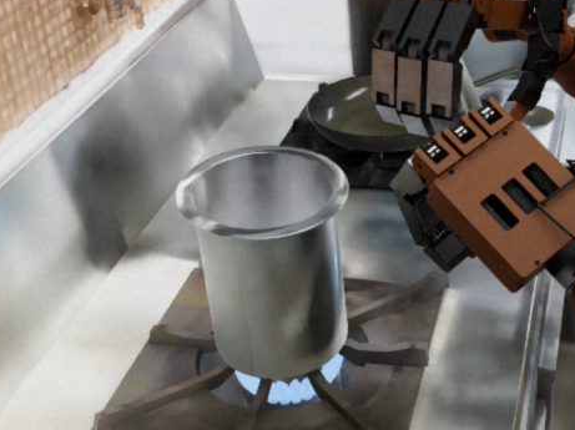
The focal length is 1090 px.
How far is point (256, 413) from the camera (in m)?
1.268
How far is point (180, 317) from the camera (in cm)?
147.3
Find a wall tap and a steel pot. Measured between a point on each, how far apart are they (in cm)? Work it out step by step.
Wall tap: at (120, 4), depth ≈ 163.1 cm
Steel pot: at (266, 252), depth ≈ 122.6 cm
Gap in the image plane ≈ 43.6 cm
Depth gap = 163.1 - 122.6 = 40.5 cm
Total distance = √(gap in the image plane² + depth gap²) = √(43.6² + 40.5²) = 59.5 cm
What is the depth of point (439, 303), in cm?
148.3
